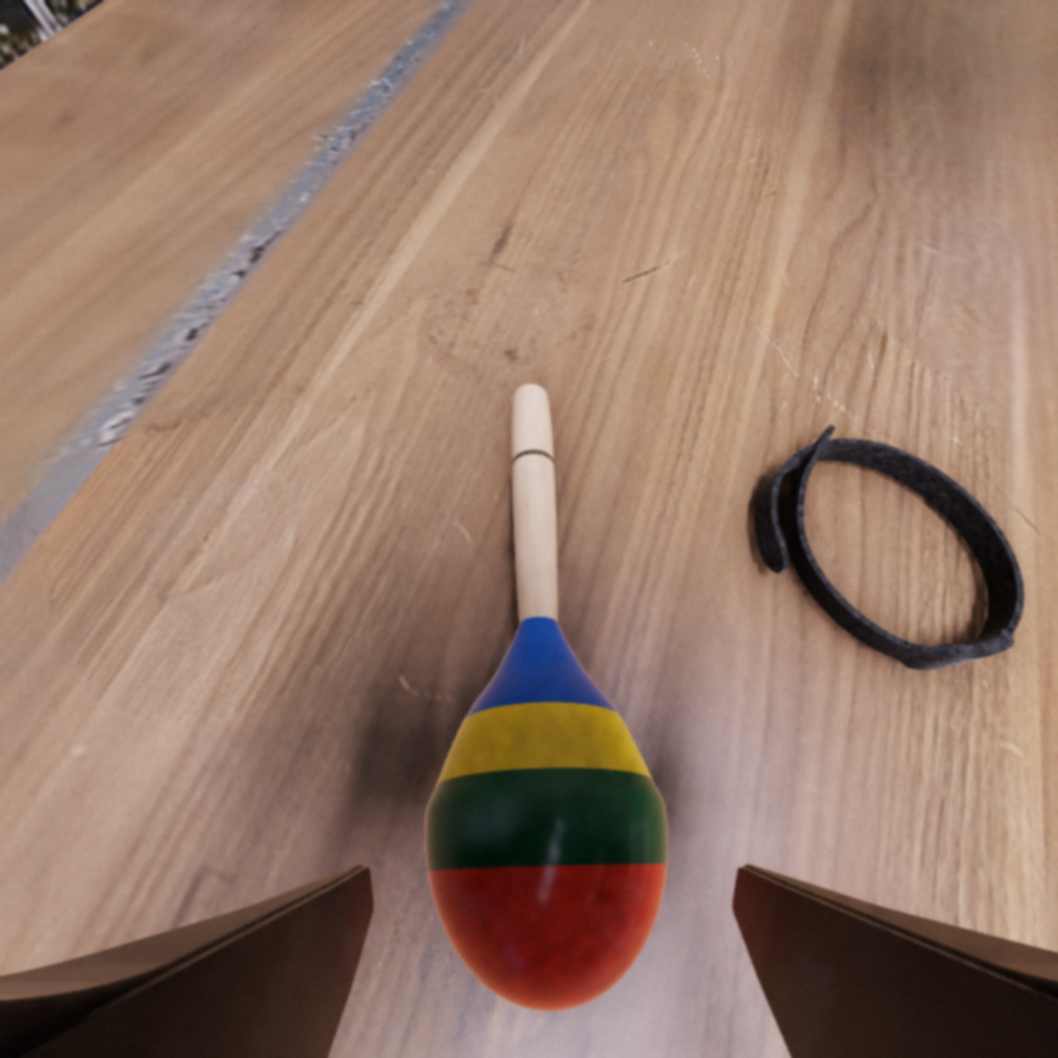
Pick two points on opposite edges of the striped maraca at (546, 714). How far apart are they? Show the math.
Real size ≈ 17.8 cm
Opposite edges: (546, 392), (546, 1010)
Size in the image = 1010 − 392 = 618 px
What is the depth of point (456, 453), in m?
0.21
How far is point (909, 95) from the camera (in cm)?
31.7
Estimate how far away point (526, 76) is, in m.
0.33
